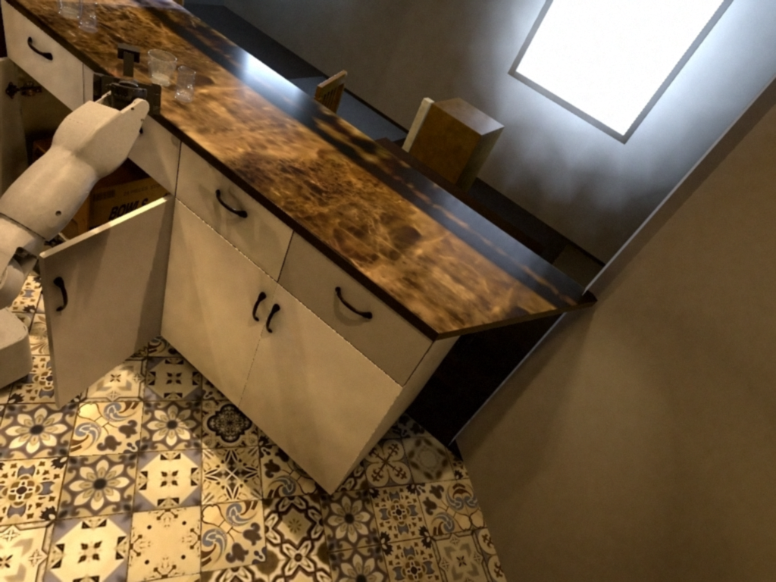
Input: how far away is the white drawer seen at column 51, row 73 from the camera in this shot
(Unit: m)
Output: 1.59
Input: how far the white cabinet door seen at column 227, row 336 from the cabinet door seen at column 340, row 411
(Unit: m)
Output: 0.49
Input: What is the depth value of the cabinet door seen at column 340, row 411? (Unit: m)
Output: 1.48
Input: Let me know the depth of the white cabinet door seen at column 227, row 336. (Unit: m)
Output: 1.65
